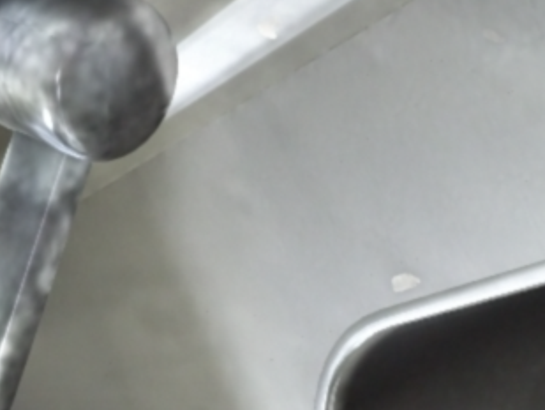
Input: What's the distance from my viewpoint to the spot at pixel <288, 13>? Roughly is fine. Write numbers in words.
Output: thirty-three centimetres
Input: Straight-line distance, the spot at pixel <288, 13> to the spot at pixel <422, 310>? Roughly is fine. Write numbers in words.
Output: seven centimetres
Input: Order the spot at pixel <78, 71> and the spot at pixel <261, 151> by distance to the camera: which is closest?
Output: the spot at pixel <78, 71>
Input: how far away is the spot at pixel <344, 108> from the camera in this shot
Roughly is fine. Write numbers in words.
Output: thirty-two centimetres
